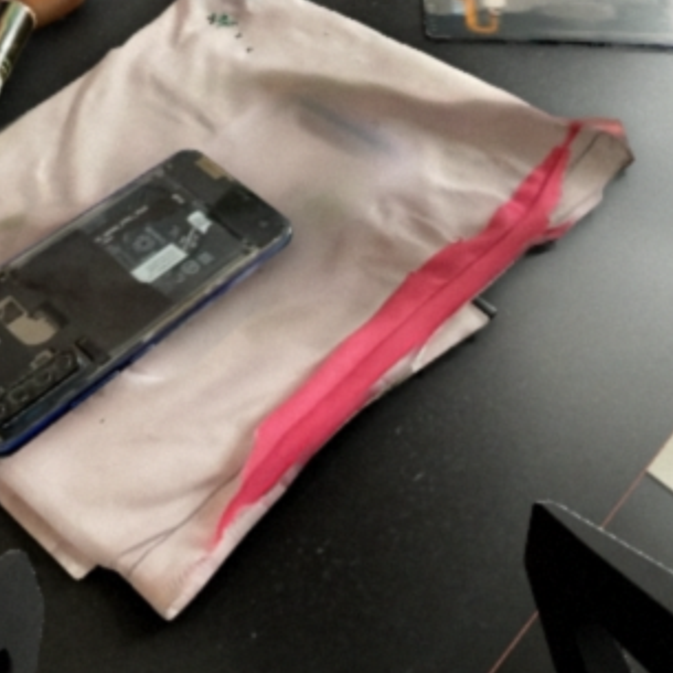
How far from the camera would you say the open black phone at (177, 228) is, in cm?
29.3 centimeters
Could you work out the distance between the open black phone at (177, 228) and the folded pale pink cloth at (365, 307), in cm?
9.0 centimeters
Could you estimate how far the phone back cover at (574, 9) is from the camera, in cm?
42.0 centimeters
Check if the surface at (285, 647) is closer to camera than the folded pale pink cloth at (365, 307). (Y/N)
Y
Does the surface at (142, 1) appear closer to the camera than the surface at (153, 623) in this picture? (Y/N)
N
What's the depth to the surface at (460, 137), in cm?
34.8 centimeters
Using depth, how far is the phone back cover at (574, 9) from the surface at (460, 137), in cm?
14.1 centimeters
